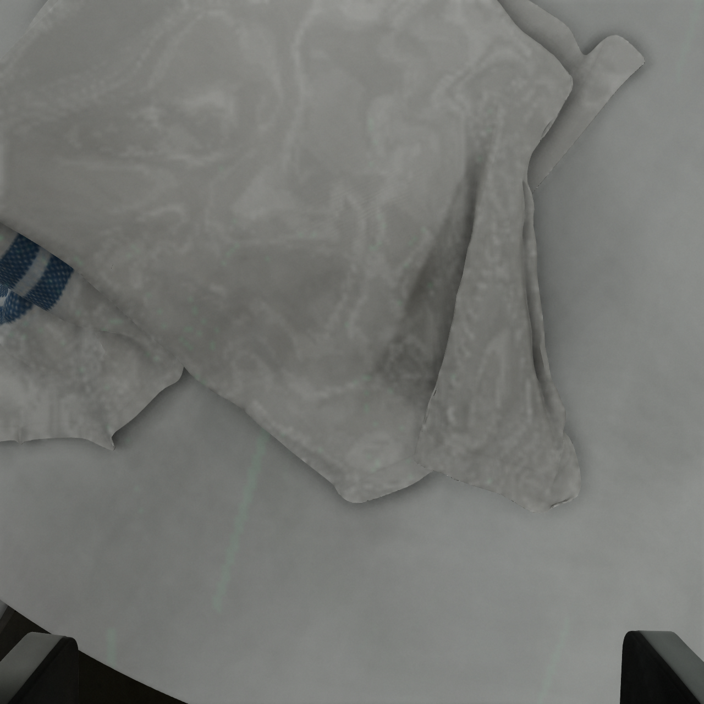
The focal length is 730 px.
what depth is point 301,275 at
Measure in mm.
258 millimeters
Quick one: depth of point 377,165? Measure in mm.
256 millimeters
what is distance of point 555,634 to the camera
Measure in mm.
285 millimeters
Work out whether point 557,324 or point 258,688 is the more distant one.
point 258,688
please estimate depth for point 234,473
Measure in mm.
322 millimeters
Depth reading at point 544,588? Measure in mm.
285 millimeters
